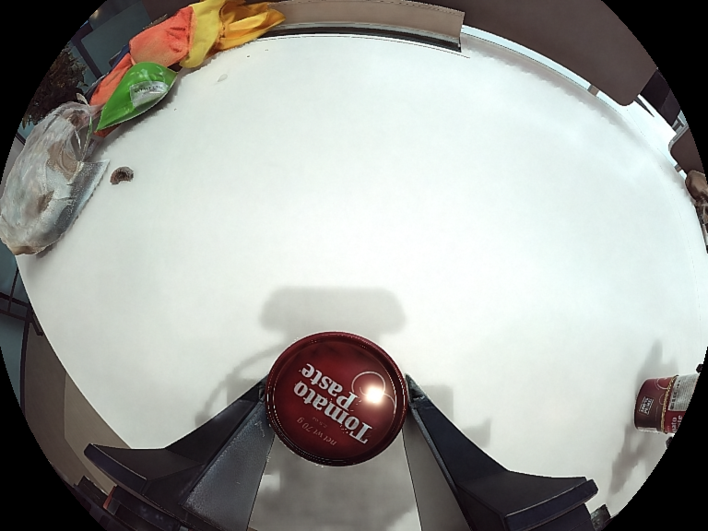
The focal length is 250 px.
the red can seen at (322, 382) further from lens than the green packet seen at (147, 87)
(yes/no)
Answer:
no
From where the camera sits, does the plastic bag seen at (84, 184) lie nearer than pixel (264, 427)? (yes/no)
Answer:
no
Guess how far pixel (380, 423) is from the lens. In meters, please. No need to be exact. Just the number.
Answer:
0.07
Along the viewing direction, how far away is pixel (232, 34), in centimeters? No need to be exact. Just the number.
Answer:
28
